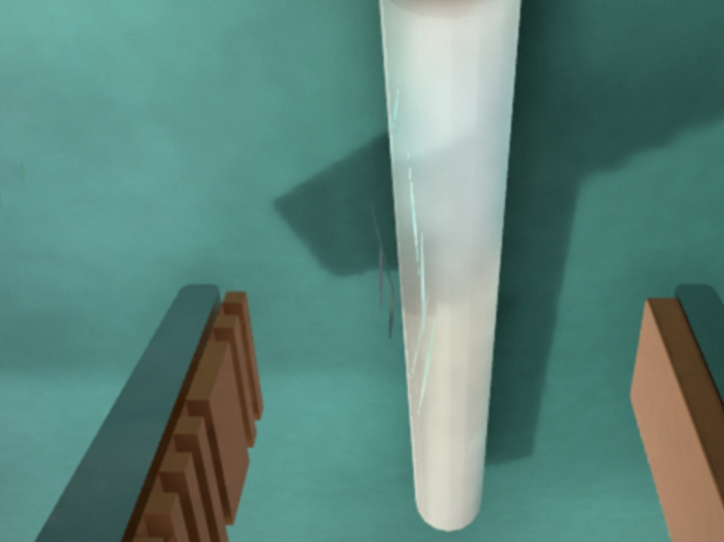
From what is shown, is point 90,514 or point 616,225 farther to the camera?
point 616,225

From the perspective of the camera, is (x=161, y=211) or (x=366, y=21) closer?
(x=366, y=21)

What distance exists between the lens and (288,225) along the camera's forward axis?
92 millimetres

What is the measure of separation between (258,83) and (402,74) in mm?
19

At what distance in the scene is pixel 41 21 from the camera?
7.2cm

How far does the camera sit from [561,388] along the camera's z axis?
116 millimetres

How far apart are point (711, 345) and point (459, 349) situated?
0.087ft

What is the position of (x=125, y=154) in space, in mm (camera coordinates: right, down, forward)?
(-24, -12, 85)

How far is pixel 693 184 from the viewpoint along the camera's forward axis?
0.083 meters

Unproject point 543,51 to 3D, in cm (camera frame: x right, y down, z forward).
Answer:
(1.6, -1.9, 7.1)

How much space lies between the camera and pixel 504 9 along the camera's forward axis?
57 mm

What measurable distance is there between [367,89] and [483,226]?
0.65 inches

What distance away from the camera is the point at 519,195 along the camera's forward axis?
0.085 meters

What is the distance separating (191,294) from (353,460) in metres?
0.061

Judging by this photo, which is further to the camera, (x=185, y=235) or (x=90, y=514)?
(x=185, y=235)

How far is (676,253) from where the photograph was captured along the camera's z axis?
0.300 feet

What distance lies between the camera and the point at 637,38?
6.9 cm
